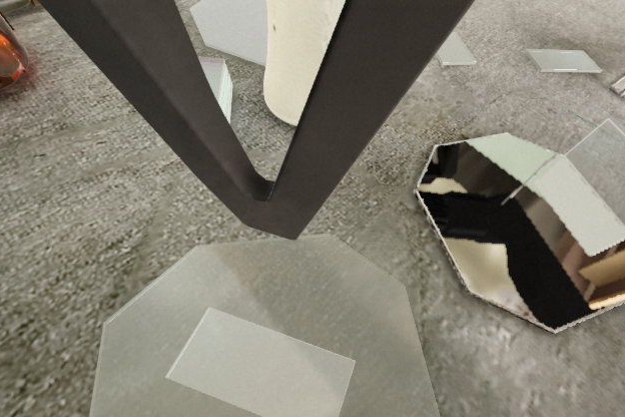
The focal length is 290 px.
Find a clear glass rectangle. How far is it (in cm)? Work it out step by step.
Position in the image: (310, 379)
Edge pixels: (188, 340), (342, 402)
Size in pixels = √((342 − 188)² + (402 − 340)²) = 166 px
Actual size ≈ 7.2 cm
Distance from the camera = focal length × actual size ÷ size in pixels = 290 × 7.2 ÷ 166 = 12.6 cm
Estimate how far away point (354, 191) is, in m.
0.187
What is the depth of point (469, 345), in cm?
15.1
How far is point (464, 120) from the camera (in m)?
0.238
